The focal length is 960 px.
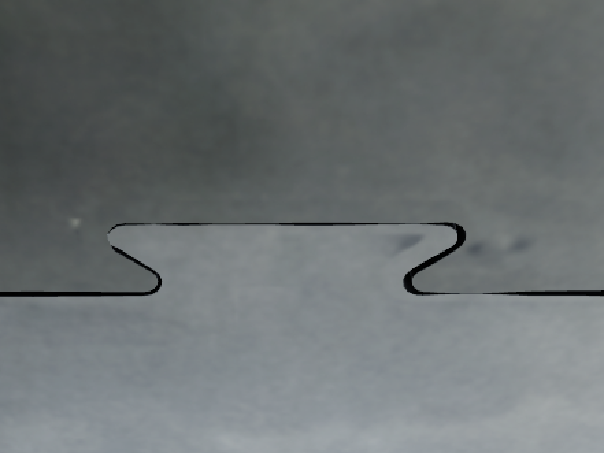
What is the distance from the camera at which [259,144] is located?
0.172 metres

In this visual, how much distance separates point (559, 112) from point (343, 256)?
0.049 meters

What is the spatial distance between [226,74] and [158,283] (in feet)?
0.173

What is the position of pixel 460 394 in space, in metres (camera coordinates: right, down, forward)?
(0.036, 0.038, 0.218)

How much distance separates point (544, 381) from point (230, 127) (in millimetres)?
96

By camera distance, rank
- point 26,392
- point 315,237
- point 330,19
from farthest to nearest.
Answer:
point 26,392
point 315,237
point 330,19

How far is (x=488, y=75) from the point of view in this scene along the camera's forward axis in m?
0.165

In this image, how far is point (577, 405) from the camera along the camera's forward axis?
0.222m

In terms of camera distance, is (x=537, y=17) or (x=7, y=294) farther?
(x=7, y=294)

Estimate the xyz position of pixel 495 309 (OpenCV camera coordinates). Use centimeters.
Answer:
(4.0, 1.7, 20.1)

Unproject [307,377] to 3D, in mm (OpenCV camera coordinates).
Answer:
(1, 33, 212)

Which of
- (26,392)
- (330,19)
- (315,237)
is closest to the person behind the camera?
(330,19)

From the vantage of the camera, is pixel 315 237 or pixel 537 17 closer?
pixel 537 17

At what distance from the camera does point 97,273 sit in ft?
0.623

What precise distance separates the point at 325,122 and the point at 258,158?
14mm

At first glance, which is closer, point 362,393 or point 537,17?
point 537,17

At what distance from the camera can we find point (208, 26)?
15.7cm

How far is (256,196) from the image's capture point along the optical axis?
179 millimetres

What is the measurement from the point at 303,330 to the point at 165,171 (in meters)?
0.050

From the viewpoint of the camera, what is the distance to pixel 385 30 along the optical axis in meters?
0.159

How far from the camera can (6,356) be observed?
0.670 feet

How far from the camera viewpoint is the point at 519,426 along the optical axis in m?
0.226

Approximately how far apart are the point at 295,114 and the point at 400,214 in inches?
1.20
